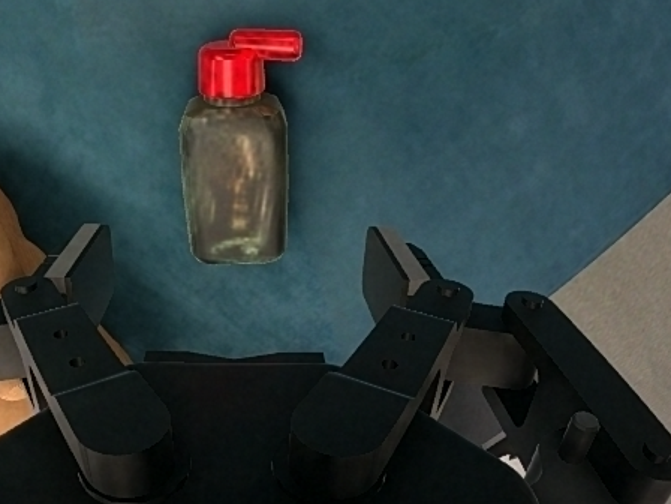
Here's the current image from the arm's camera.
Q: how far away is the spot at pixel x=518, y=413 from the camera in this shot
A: about 11 cm
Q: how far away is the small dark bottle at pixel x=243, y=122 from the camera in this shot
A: about 21 cm
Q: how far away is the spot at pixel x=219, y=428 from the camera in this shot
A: about 7 cm
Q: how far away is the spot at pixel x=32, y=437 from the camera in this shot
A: about 6 cm
